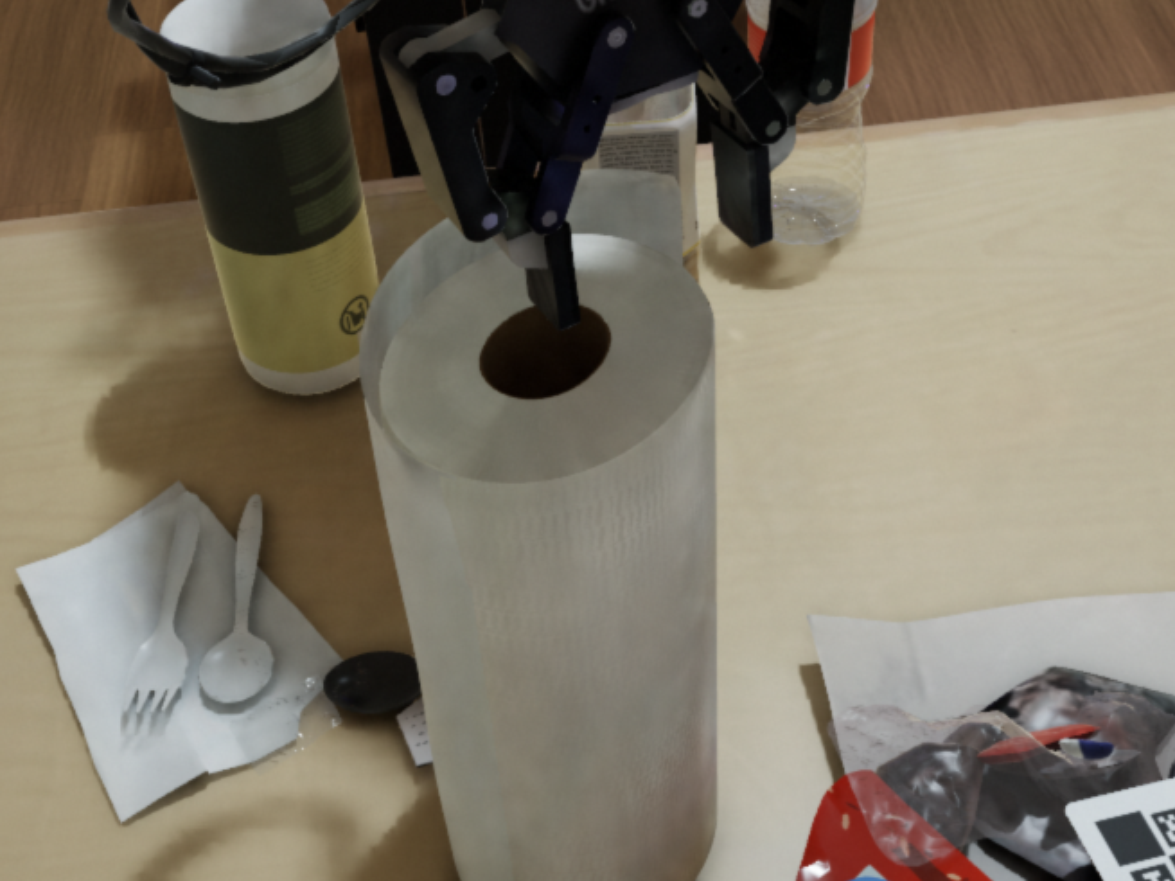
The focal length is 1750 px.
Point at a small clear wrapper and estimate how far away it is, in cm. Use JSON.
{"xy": [288, 738], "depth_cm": 79.0}
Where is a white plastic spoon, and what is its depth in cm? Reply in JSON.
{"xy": [239, 680], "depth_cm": 82.0}
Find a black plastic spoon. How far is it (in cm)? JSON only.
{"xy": [358, 687], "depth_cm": 81.2}
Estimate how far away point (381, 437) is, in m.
0.55
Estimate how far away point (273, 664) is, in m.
0.83
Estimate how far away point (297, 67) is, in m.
0.82
